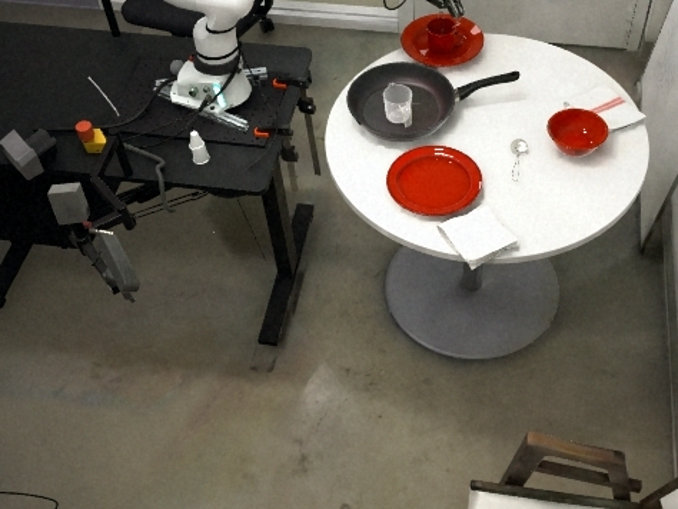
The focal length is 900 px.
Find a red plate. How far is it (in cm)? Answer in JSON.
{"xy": [421, 179], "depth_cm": 244.7}
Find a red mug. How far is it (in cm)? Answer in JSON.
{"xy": [439, 45], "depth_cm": 275.1}
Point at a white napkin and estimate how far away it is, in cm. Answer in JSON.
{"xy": [488, 238], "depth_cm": 228.6}
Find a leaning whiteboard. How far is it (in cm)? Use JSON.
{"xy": [665, 99], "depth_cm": 325.4}
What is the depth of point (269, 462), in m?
2.728
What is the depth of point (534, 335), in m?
2.975
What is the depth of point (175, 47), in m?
2.729
